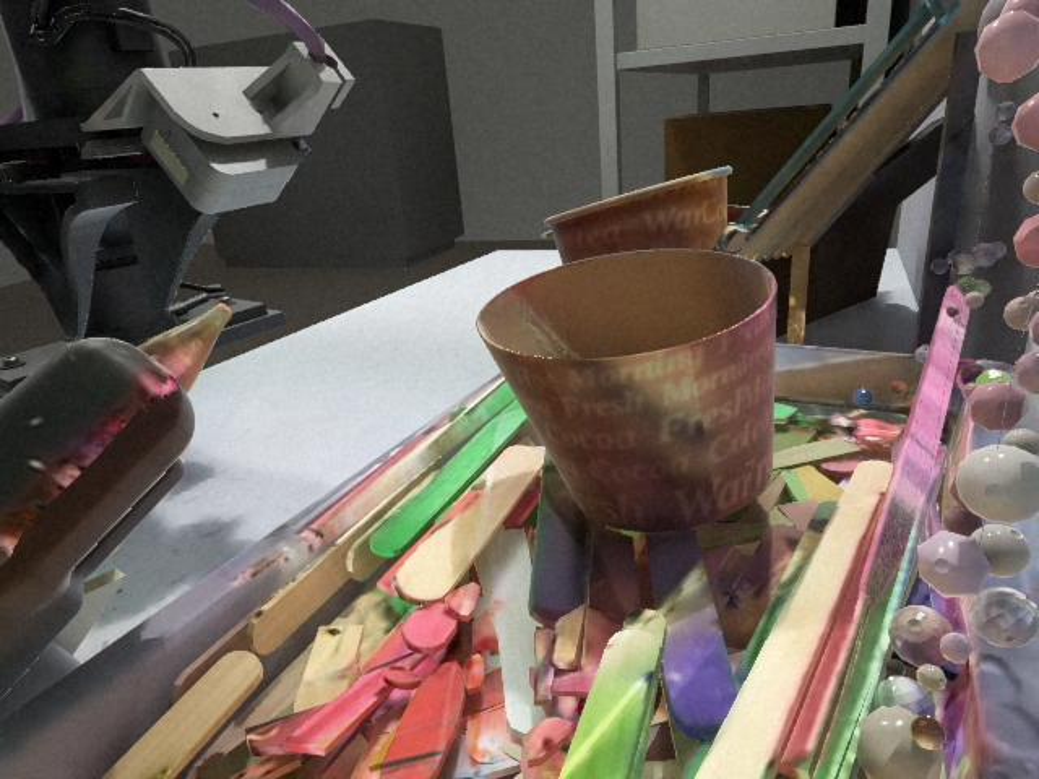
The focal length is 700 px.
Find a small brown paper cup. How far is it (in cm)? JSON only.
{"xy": [620, 361], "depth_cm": 13.8}
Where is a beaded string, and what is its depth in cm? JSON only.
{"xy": [987, 473], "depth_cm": 7.6}
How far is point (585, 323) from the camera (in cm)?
20.1
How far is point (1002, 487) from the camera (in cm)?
7.5
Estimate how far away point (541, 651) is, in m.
0.139
